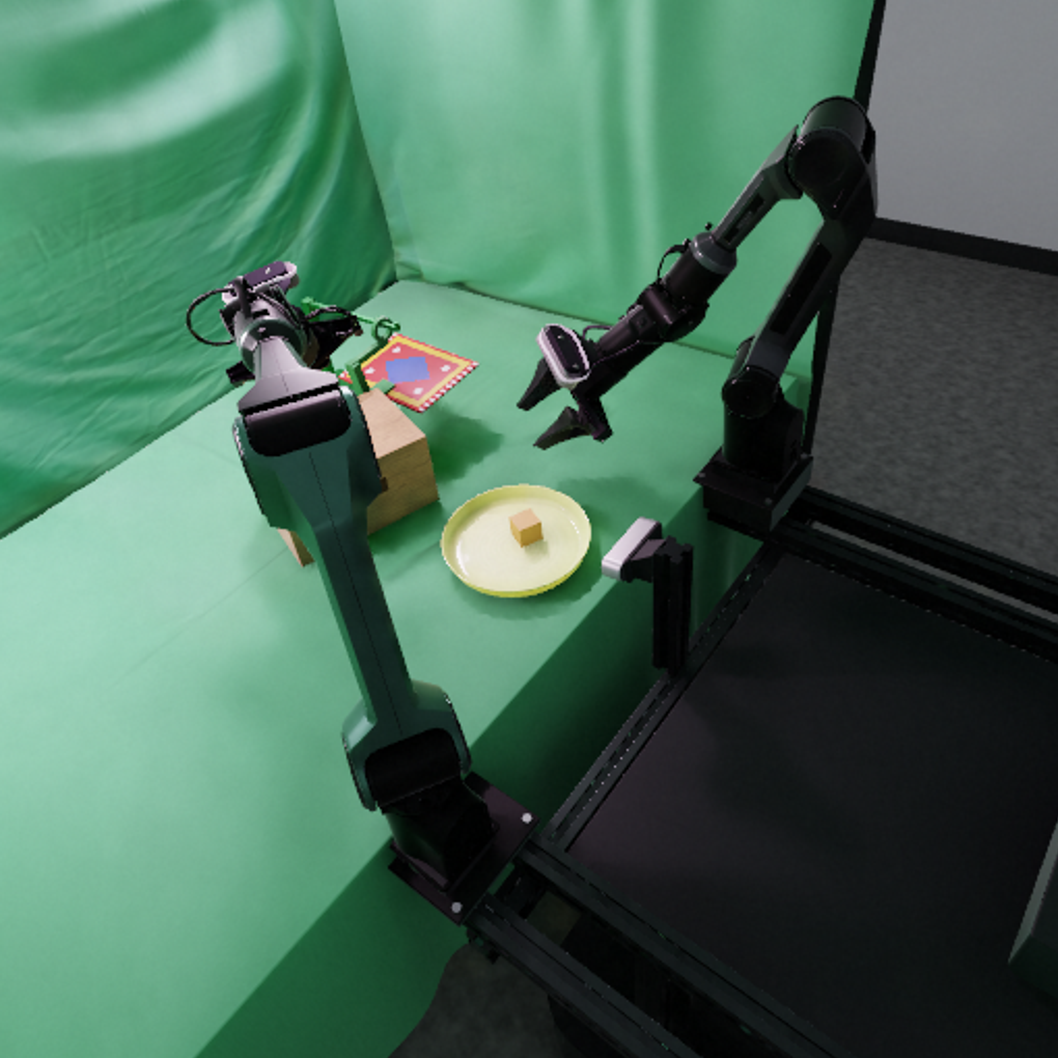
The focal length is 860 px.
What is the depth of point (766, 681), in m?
0.964
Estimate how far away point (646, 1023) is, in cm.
70.4
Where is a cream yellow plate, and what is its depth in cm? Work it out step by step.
Position in the image: (567, 534)
Edges: (442, 541), (588, 541)
Apparent size = 588 - 442 = 146 px
Real size ≈ 18.1 cm
Distance = focal length · real size / apparent size = 860 · 18.1 / 146 = 106.6 cm
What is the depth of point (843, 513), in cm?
111.3
